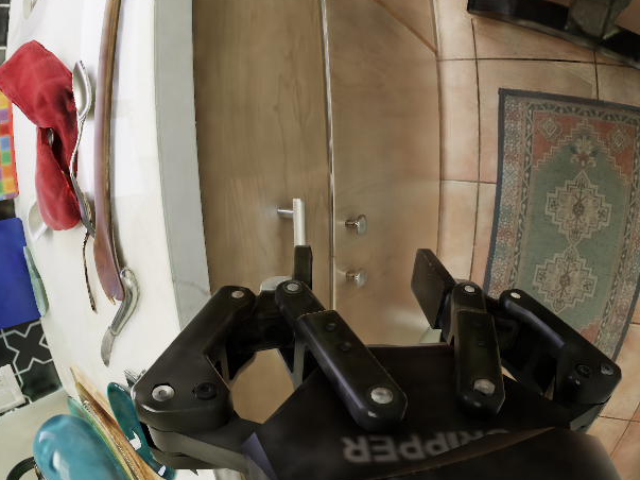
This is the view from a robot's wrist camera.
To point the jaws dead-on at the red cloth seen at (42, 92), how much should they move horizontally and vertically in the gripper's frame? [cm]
left: 28.8, up: 10.3
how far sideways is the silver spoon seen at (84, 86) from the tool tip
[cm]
left: 23.5
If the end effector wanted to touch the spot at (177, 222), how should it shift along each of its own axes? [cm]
left: 11.8, down: 1.0, forward: 8.3
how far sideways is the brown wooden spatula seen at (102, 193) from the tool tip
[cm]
left: 19.8
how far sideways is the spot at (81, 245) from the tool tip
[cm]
left: 28.2
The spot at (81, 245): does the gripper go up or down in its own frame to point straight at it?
down
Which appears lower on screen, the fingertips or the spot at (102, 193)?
the fingertips
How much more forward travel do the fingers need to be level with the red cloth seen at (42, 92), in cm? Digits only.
15.4
